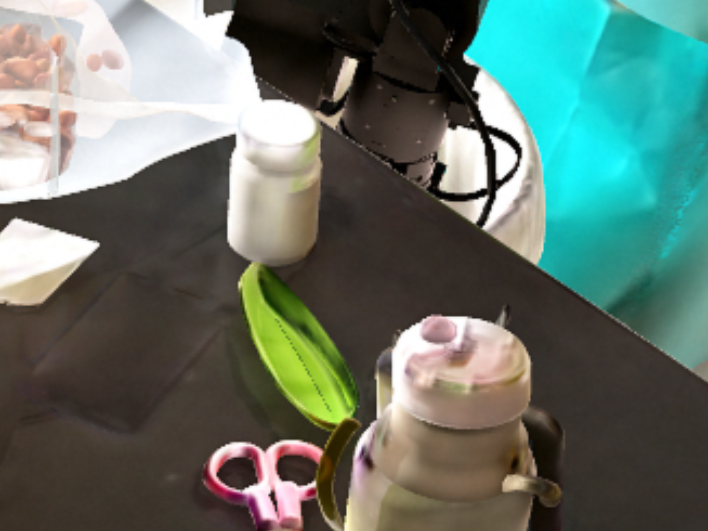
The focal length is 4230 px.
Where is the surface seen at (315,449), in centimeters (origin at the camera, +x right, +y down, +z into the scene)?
(-1.7, 8.0, 183.9)

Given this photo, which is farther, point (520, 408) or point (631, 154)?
point (631, 154)

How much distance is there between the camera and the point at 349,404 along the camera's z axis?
1865 mm

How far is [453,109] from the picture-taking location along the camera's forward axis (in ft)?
7.34

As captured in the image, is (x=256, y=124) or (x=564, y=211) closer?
(x=256, y=124)

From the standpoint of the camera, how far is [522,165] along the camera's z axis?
2.30 metres

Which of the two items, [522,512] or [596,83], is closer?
[522,512]

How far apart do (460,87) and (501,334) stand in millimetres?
537

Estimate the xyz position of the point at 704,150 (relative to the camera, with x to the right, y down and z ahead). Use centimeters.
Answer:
(19.8, -6.5, 239.0)

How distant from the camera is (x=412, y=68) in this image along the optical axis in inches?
86.74

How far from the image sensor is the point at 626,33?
2381 mm

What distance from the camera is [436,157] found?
2.29 meters

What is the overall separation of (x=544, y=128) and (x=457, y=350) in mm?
849

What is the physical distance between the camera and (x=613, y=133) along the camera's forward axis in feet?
7.89

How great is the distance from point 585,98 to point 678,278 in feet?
0.43

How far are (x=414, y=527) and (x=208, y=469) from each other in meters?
0.25

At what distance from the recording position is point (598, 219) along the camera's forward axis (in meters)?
2.43
